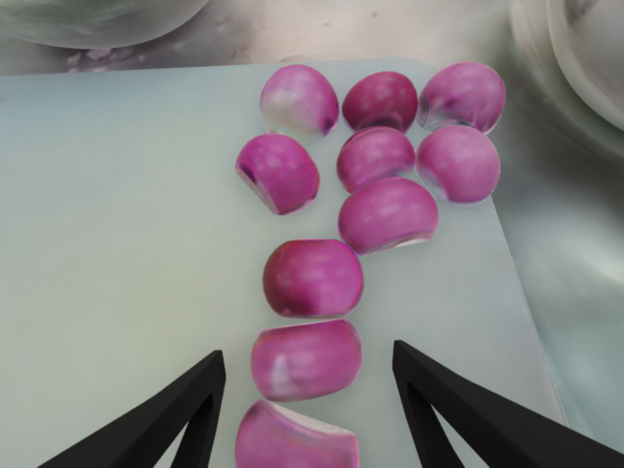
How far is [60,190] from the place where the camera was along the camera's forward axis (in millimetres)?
150

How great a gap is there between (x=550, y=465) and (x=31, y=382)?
18.3cm

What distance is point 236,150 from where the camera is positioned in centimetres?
16.0

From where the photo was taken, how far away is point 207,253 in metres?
0.141

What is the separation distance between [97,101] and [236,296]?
0.506 ft

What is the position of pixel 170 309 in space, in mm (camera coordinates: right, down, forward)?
(-69, 37, 131)

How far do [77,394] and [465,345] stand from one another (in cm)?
17.8

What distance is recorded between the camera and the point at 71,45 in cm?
18.8

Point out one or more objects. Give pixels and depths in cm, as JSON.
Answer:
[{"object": "onion", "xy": [299, 358], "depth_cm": 10.2}]

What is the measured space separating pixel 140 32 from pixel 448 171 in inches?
8.75

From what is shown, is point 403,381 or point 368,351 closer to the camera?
point 403,381

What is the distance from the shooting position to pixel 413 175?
157 millimetres

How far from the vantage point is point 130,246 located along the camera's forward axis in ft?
0.463

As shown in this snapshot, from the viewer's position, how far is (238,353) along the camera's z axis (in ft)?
0.413

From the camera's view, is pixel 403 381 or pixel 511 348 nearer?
pixel 403 381

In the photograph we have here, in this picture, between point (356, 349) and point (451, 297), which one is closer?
point (356, 349)

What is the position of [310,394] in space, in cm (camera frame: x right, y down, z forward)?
(0.0, 6.0, 10.2)

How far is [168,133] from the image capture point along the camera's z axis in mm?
163
